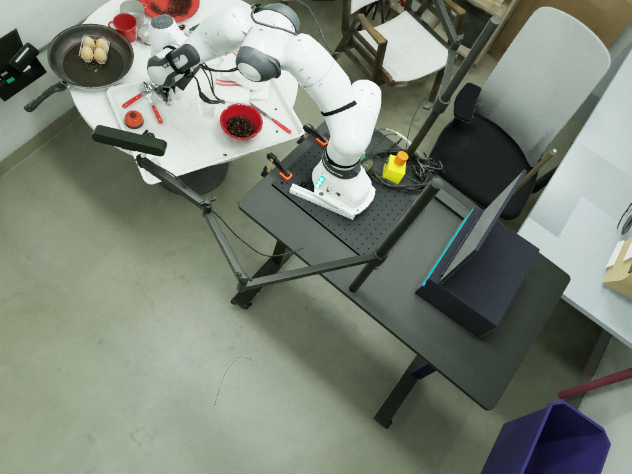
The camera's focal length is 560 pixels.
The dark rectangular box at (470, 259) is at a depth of 1.76 meters.
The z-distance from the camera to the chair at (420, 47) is 3.02 meters.
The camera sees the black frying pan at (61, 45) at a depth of 2.16 meters.
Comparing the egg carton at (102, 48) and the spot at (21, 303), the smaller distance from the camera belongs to the egg carton at (102, 48).
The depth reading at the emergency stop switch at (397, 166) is 1.93 meters.
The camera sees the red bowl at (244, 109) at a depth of 2.17 meters.
